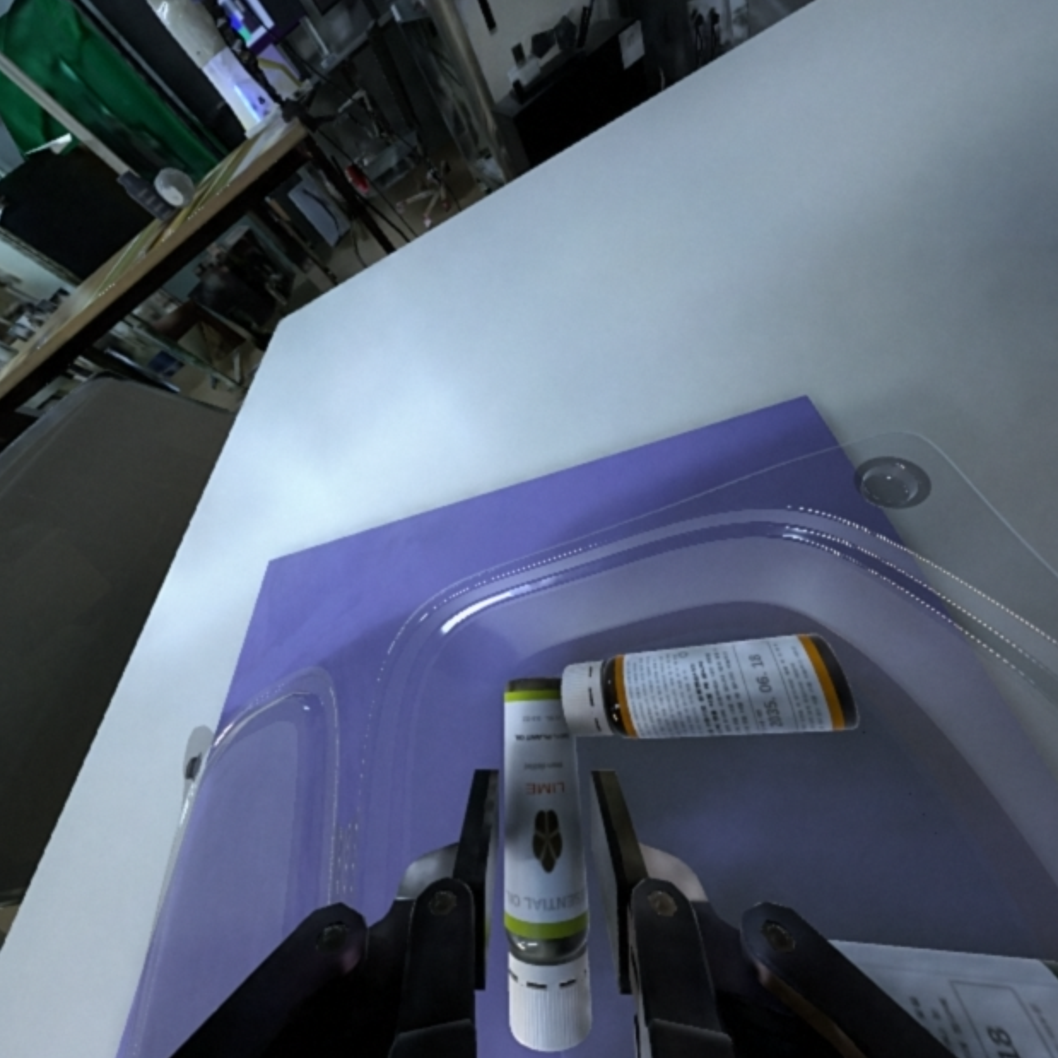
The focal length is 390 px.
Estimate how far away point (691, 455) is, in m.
0.174
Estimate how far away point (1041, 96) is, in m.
0.188
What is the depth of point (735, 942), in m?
0.074
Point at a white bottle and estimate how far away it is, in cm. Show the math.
Location: (542, 812)
Endpoints: (504, 818), (581, 818)
Apparent size = 581 - 504 = 77 px
Physical size ~ 2.3 cm
Depth = focal length * physical size / apparent size = 390 * 2.3 / 77 = 11.6 cm
